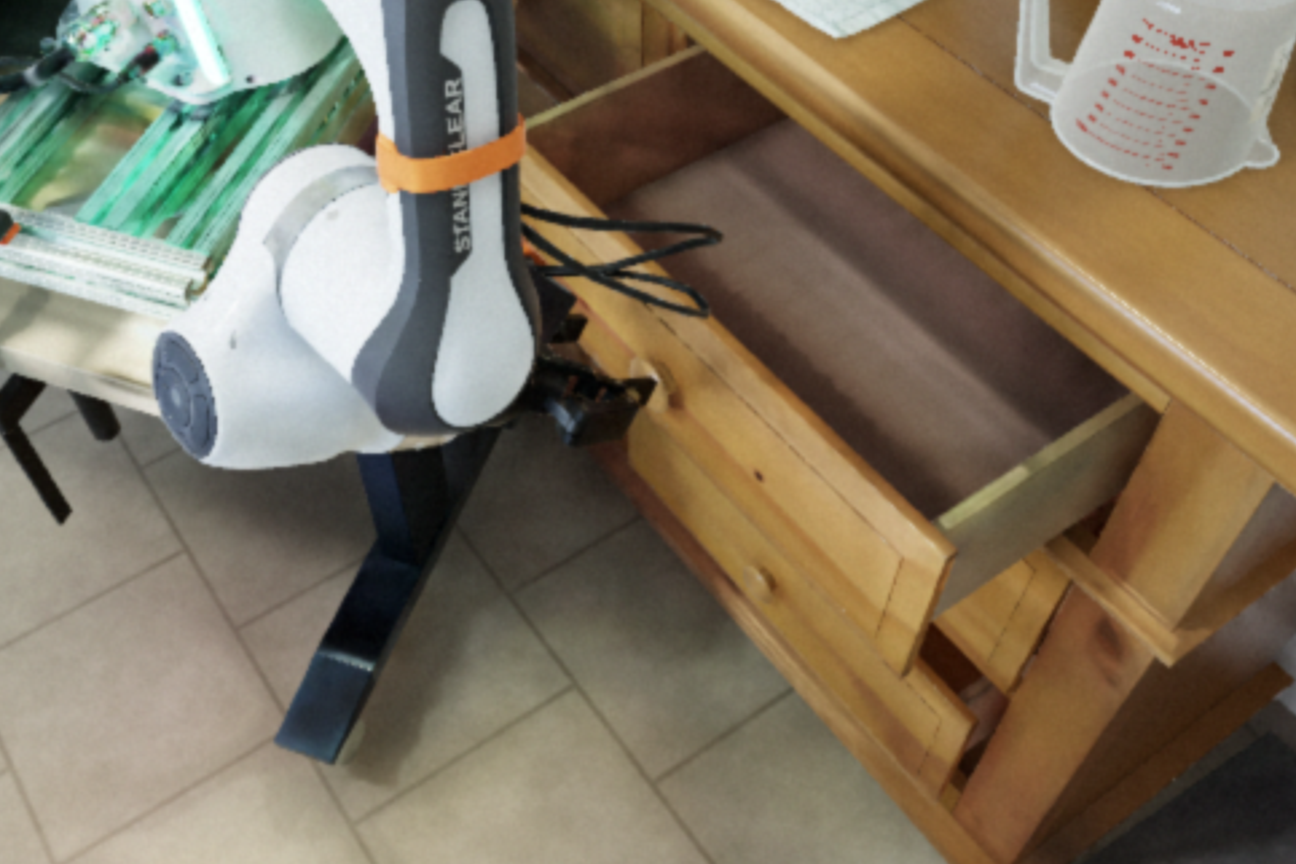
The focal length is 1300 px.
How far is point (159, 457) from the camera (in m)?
1.81
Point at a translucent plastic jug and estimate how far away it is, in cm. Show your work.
Location: (1181, 22)
Endpoints: (1017, 37), (1290, 57)
Span in pixels = √((1290 − 1017)² + (57 − 37)²) = 274 px
Actual span ≈ 16.0 cm
Depth = focal length × actual span ÷ span in pixels = 1300 × 16.0 ÷ 274 = 75.9 cm
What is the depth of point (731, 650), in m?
1.60
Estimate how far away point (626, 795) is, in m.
1.50
